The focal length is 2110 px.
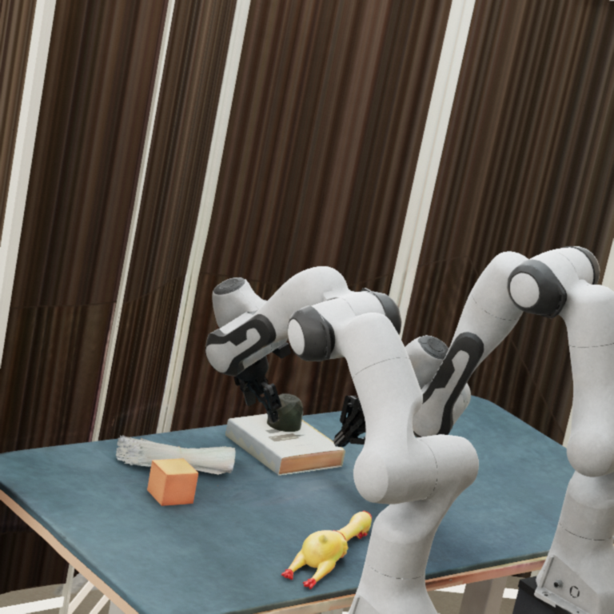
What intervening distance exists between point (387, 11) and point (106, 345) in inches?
40.01

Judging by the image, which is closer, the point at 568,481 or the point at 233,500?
the point at 233,500

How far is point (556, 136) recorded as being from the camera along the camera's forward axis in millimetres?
4989

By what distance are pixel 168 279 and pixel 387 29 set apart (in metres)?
0.789

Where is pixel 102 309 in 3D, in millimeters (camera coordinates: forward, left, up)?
(4677, 452, -6)

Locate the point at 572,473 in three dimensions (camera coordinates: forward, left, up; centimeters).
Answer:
(478.2, -60.0, -37.7)

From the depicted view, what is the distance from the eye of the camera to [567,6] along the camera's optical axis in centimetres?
486.5

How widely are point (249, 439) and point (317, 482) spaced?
0.599 feet

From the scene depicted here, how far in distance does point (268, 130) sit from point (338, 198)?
234mm

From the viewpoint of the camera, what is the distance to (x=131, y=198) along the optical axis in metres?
4.601

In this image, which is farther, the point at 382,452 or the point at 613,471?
the point at 613,471

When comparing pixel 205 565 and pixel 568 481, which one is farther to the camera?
pixel 568 481

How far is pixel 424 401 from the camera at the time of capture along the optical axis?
4.222m

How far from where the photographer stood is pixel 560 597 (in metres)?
4.136

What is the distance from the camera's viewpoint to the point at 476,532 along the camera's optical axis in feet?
14.418

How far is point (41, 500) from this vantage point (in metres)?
4.149

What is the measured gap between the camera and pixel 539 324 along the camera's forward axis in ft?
16.931

